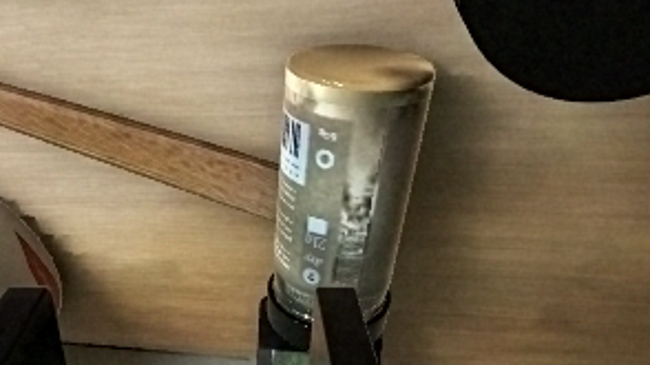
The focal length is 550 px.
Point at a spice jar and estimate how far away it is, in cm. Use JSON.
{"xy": [334, 211], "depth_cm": 18.2}
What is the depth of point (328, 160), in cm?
17.4
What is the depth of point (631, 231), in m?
0.22
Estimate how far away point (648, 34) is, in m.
0.08
